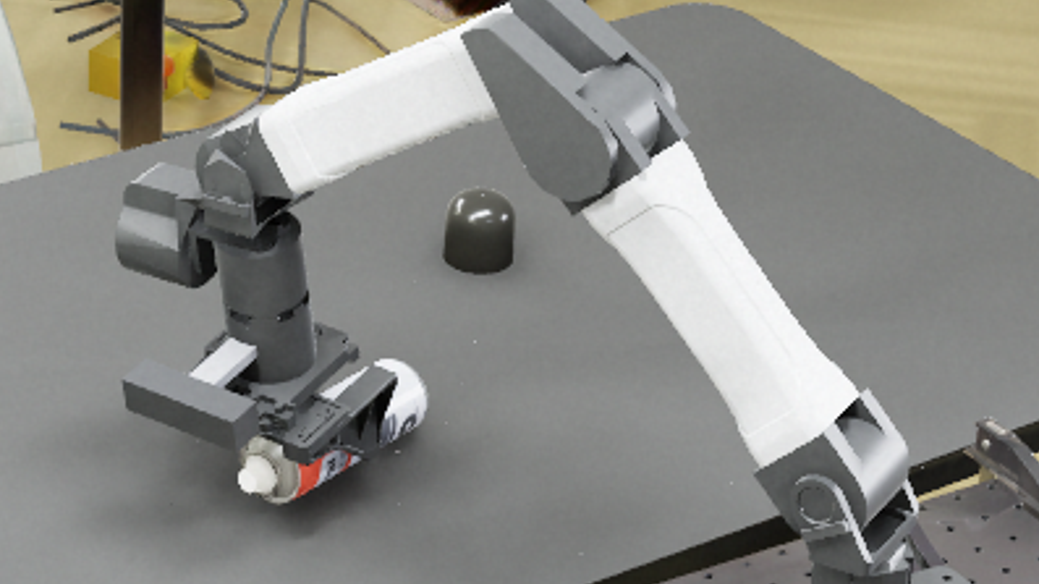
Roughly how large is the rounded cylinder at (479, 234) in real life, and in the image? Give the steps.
Actual span ≈ 6.4 cm
Opposite edges: (476, 274), (483, 188)
Span in pixels = √((483 - 476)² + (274 - 188)²) = 86 px
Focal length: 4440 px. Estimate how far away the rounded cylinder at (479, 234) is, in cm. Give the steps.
Distance = focal length × actual span / span in pixels = 4440 × 6.4 / 86 = 330.4 cm
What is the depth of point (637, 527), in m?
3.002
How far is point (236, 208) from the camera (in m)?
2.808
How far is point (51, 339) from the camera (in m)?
3.151
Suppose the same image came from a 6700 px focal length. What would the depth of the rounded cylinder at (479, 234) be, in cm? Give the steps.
Distance = focal length × actual span / span in pixels = 6700 × 6.4 / 86 = 498.6 cm
